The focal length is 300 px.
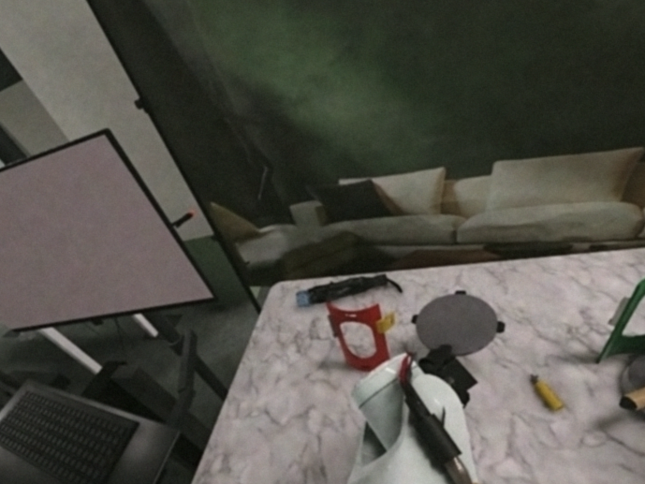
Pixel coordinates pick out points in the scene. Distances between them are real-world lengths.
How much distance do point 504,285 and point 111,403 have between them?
44.80 inches

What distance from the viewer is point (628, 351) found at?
20.36 inches

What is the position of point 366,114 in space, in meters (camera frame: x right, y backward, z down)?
(0.116, -0.890, -0.335)

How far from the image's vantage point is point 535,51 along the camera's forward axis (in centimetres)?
74.0

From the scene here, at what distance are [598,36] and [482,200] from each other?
0.39 meters

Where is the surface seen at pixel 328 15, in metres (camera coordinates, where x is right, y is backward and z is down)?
(0.007, -0.796, -0.521)

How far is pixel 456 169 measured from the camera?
0.92 m

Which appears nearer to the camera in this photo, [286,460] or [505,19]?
[286,460]

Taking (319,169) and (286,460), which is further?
(319,169)

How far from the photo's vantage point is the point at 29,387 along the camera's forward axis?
2.244 ft

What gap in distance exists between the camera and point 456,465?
0.623 feet

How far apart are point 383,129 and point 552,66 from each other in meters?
0.37

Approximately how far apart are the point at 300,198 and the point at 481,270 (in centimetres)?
63.7

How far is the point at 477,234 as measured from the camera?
1.00m

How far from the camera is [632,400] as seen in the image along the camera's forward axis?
39.4cm

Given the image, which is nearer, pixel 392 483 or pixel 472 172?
pixel 392 483

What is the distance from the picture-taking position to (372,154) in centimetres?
94.3
